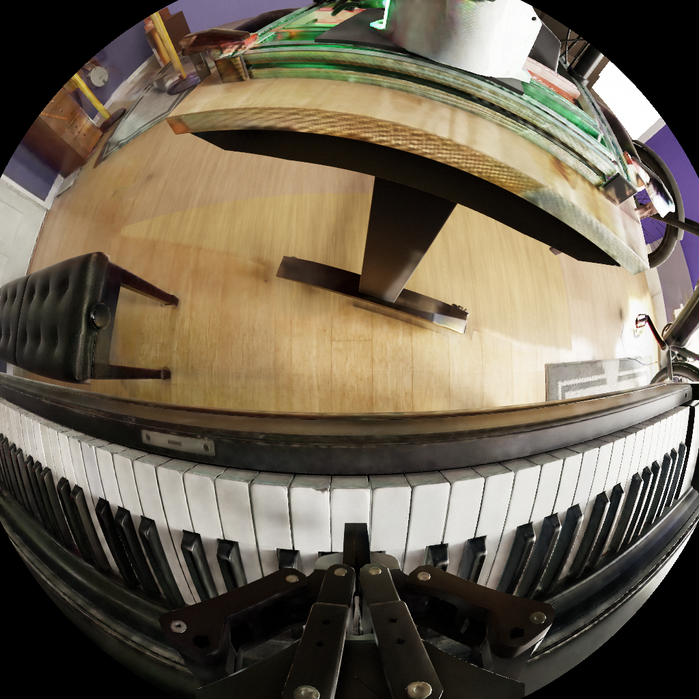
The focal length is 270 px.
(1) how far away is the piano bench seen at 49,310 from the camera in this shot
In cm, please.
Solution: 40.3
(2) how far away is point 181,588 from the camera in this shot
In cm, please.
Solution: 12.7
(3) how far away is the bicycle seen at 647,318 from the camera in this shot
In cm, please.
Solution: 73.6
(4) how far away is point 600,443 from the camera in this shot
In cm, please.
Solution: 14.9
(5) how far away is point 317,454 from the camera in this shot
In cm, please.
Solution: 15.7
